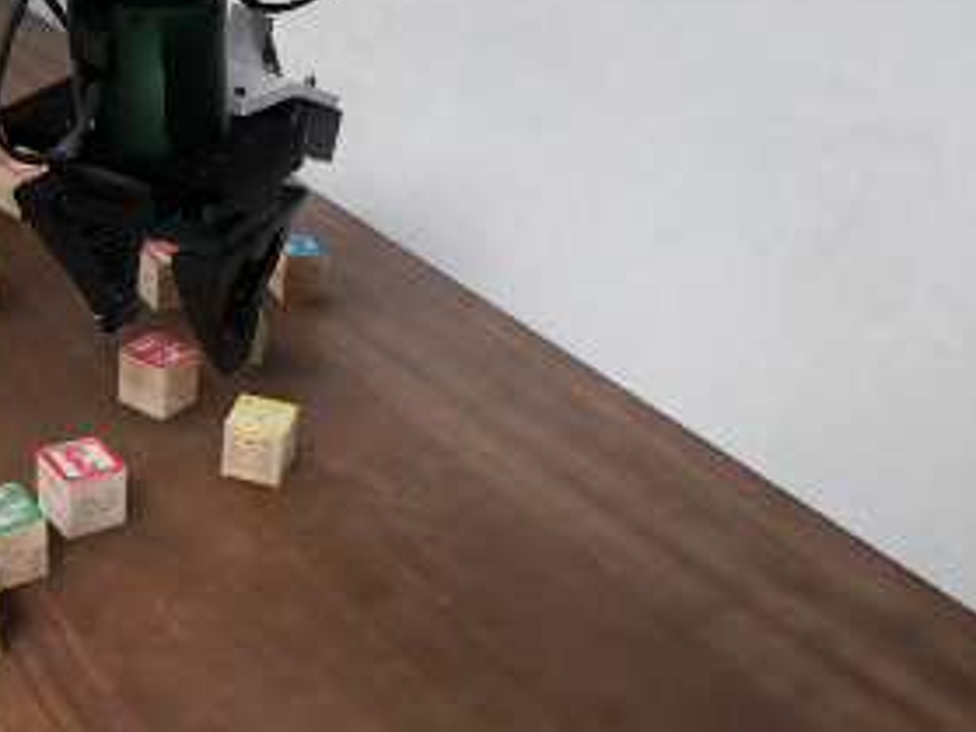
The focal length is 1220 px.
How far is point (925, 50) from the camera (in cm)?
55.1
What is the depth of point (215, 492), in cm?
58.7
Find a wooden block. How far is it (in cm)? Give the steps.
Pixel: (85, 464)
Opposite edges: (82, 437), (82, 534)
Apparent size = 534 − 437 = 97 px
Actual size ≈ 4.4 cm
Depth = focal length × actual size ÷ apparent size = 1220 × 4.4 ÷ 97 = 55.3 cm
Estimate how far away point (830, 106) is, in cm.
59.3
